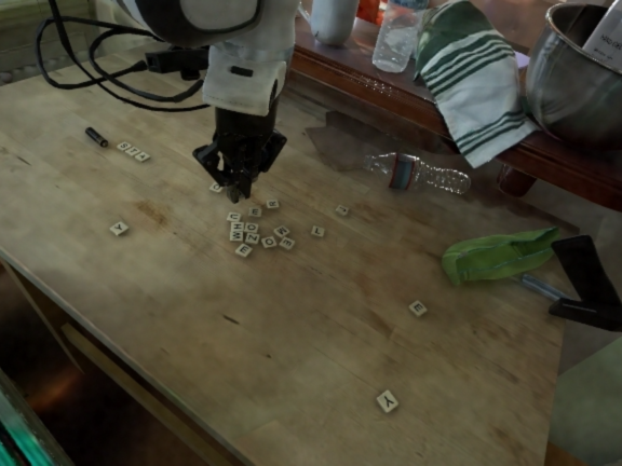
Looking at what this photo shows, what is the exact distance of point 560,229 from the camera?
700 millimetres

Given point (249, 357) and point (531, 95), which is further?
point (531, 95)

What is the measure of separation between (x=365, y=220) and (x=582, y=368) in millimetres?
940

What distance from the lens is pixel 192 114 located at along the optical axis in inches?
29.97

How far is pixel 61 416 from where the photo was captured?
1.16 meters

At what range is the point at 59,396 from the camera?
1.20 metres

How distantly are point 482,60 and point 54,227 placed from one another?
68.9cm

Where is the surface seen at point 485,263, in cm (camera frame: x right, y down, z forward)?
(28.0, 5.0, 60.6)

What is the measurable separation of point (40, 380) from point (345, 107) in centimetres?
130.8

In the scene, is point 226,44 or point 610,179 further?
point 610,179

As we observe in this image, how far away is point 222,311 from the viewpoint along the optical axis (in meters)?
0.47

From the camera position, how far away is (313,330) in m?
0.47

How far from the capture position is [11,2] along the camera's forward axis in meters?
1.04

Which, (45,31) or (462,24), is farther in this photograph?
(45,31)

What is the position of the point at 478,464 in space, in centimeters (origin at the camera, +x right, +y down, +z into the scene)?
(17.8, 24.6, 40.1)

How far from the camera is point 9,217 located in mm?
516

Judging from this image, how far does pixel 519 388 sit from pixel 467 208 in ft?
1.09
